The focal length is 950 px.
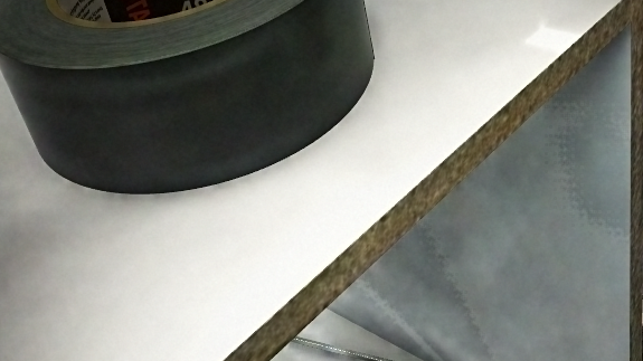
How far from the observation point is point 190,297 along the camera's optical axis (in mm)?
264

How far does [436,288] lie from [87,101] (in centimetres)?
31.8

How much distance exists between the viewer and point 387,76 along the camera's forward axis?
0.333 m

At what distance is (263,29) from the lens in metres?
0.280

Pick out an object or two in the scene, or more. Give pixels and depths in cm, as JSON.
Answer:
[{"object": "hex key", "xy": [360, 354], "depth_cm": 62.4}]

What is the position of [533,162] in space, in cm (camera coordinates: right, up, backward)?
(9.8, 0.8, -43.7)

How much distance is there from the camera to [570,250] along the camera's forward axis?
45.5 centimetres

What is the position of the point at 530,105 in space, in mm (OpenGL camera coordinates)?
(70, 25, -318)

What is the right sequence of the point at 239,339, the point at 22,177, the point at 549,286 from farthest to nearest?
the point at 549,286
the point at 22,177
the point at 239,339

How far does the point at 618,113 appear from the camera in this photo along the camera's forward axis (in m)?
0.385

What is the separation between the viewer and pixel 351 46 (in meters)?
0.314

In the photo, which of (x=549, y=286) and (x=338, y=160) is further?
(x=549, y=286)

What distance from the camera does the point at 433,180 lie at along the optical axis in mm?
289

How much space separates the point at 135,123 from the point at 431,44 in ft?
0.382

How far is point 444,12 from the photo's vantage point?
0.361 metres

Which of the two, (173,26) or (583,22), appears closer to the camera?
(173,26)

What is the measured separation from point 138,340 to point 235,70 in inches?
3.27

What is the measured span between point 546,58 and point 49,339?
18.4 centimetres
